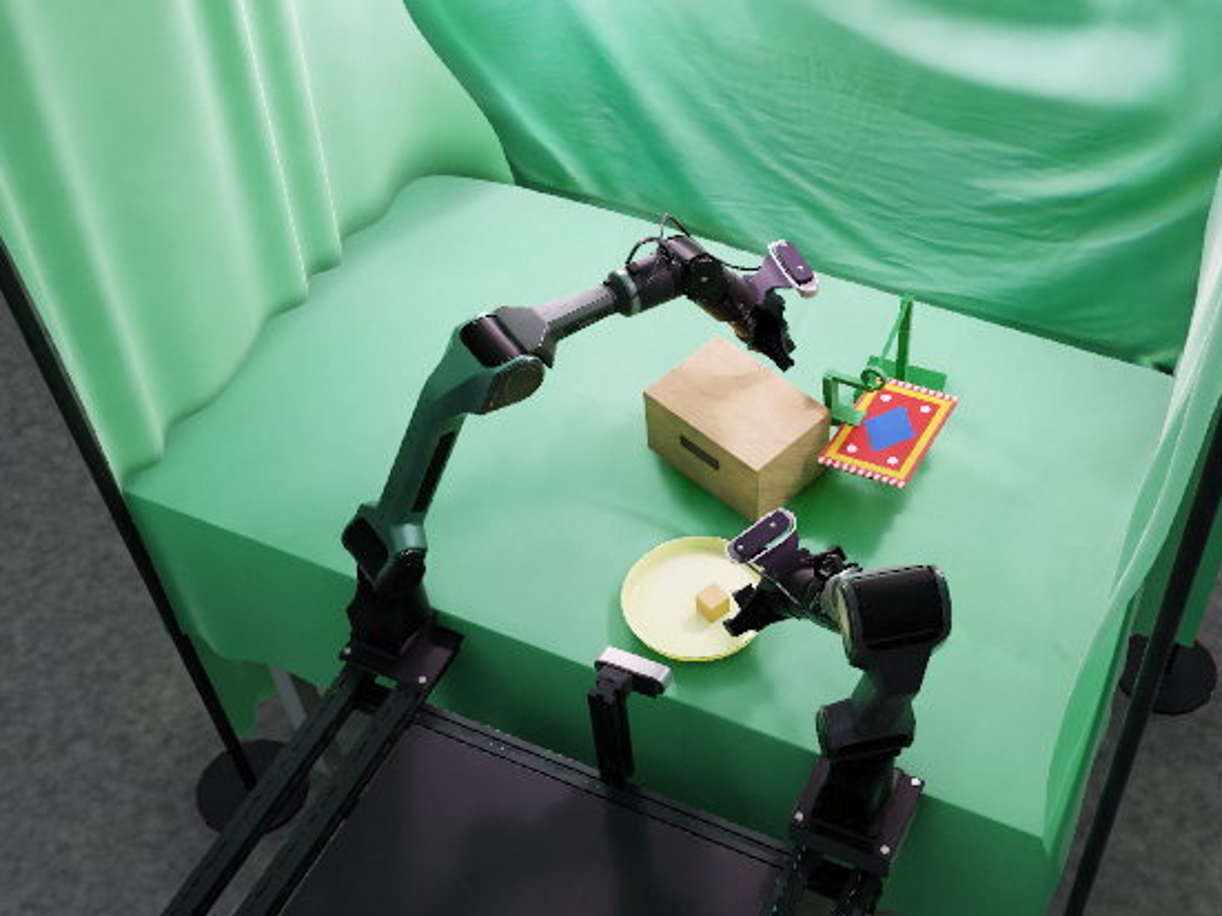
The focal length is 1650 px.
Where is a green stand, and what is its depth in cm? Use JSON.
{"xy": [903, 344], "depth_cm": 218.9}
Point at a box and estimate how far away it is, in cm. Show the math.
Location: (730, 435)
Opposite edges: (663, 376), (811, 480)
Apparent span = √((811 − 663)² + (480 − 376)²) = 181 px
True span ≈ 23.4 cm
Depth = focal length × true span / apparent span = 1650 × 23.4 / 181 = 213.3 cm
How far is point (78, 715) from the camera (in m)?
2.777
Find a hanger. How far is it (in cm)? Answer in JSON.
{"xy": [837, 418], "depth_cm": 212.2}
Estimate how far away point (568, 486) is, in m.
2.149
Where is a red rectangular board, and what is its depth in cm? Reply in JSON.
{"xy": [894, 433], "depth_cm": 210.7}
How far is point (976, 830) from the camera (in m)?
1.892
